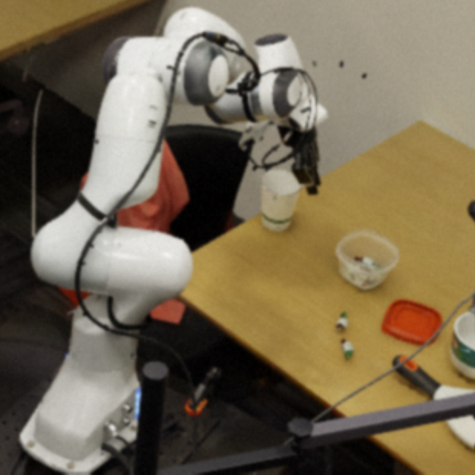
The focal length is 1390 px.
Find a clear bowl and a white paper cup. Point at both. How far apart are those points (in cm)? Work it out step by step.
Clear bowl: at (388, 252), depth ≈ 287.6 cm
White paper cup: at (288, 187), depth ≈ 299.2 cm
Offset in the image plane ≈ 24.0 cm
Depth offset = 299.2 - 287.6 = 11.6 cm
Straight-line distance = √(offset in the image plane² + depth offset²) = √(24.0² + 11.6²) = 26.7 cm
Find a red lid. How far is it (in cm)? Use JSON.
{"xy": [406, 328], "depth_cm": 275.6}
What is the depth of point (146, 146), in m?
2.181
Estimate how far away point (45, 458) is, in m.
2.278
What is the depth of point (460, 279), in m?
2.913
